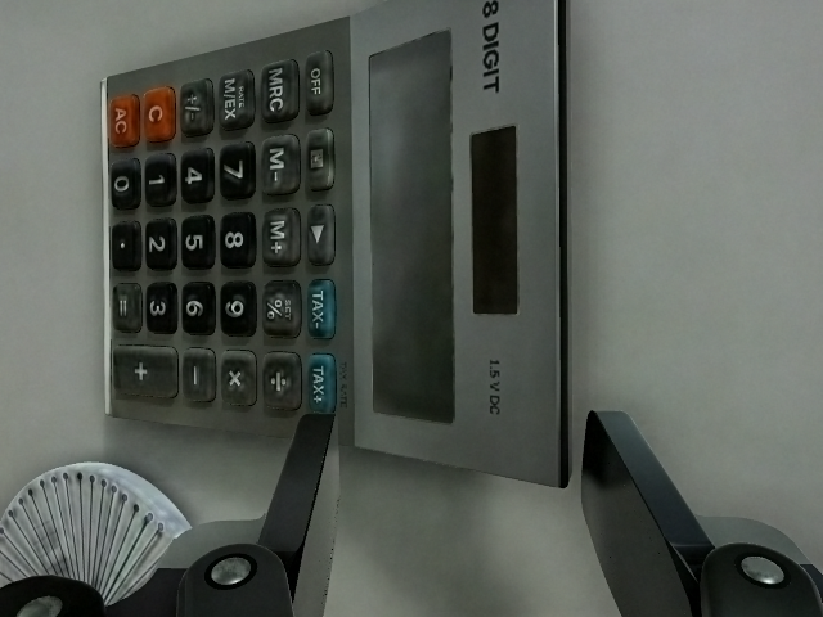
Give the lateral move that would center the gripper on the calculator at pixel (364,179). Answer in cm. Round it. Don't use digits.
Two centimetres to the left.
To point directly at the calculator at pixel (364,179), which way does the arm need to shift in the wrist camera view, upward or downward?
Up.
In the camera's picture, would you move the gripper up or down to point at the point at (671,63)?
Up.
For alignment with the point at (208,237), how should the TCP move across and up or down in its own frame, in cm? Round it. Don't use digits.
Six centimetres to the left, then three centimetres up.
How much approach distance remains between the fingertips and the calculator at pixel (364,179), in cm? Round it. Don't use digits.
Four centimetres.
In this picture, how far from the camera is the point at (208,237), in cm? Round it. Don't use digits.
Seventeen centimetres.
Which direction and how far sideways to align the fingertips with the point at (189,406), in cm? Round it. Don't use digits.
Seven centimetres to the left.
